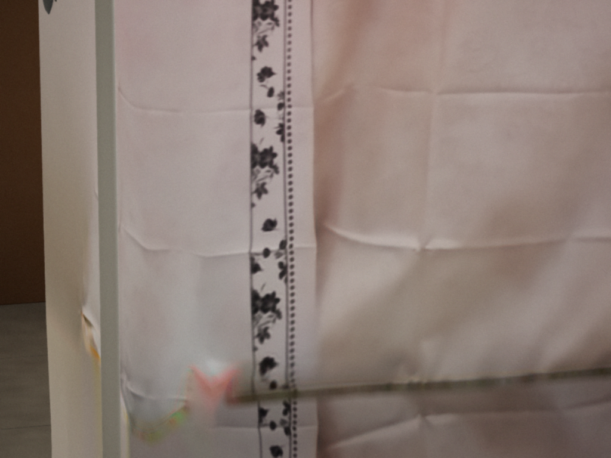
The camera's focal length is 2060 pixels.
Prompt: Give me the depth of the spot at [111, 142].
A. 7.6 feet
B. 16.6 feet
Response: A

Prompt: the depth at the spot at [104, 387]?
A. 7.8 feet
B. 14.7 feet
C. 4.2 feet
Response: A

Prompt: Give me the range from the camera to the spot at [115, 214].
A. 7.7 feet
B. 5.3 feet
Response: A

Prompt: How far back from the lens is the spot at [112, 220]?
A. 7.7 feet
B. 16.4 feet
Response: A

Prompt: What's the depth of the spot at [115, 317] in this frame?
A. 13.3 feet
B. 7.8 feet
Response: B

Prompt: the camera and the spot at [104, 438] more than 3.6 feet apart?
A. No
B. Yes
Response: B

Prompt: What is the distance between the camera and the spot at [111, 180]?
A. 12.6 feet
B. 7.7 feet
Response: B

